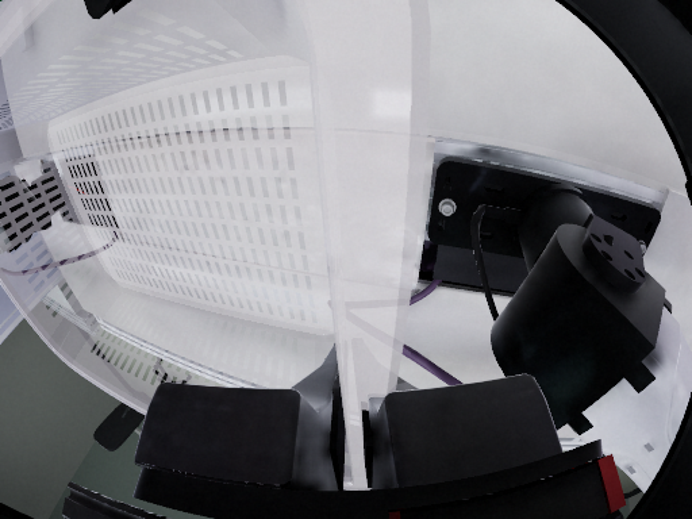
Query: Where along the depth axis is the plastic basket near (x=364, y=104), counting from the camera in meters?
Result: About 0.033 m
Query: How far back from the lens is the surface at (x=548, y=150) in meters?
Result: About 0.191 m
Query: the depth at the surface at (x=542, y=199) in meters?
Result: About 0.190 m
Query: What is the depth value of the surface at (x=579, y=346) in meters?
Result: About 0.101 m
Query: For this image, is the camera closer to the surface at (x=665, y=311) or not, when compared with the surface at (x=683, y=293)? (Y/N)
Result: Y
Query: Does the surface at (x=646, y=362) lie farther from the camera than the surface at (x=448, y=127)? (Y/N)
Result: N
Query: Straight-line distance, the plastic basket near (x=364, y=104) to the surface at (x=542, y=199) in meters?
Result: About 0.208 m
